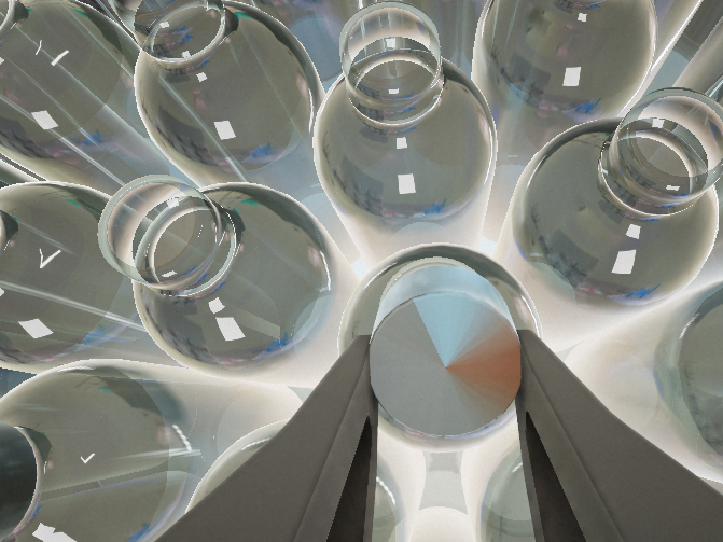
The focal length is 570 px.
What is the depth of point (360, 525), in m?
0.09
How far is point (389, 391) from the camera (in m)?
0.10
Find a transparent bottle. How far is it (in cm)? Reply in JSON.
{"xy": [608, 183], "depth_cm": 14.2}
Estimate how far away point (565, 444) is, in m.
0.07
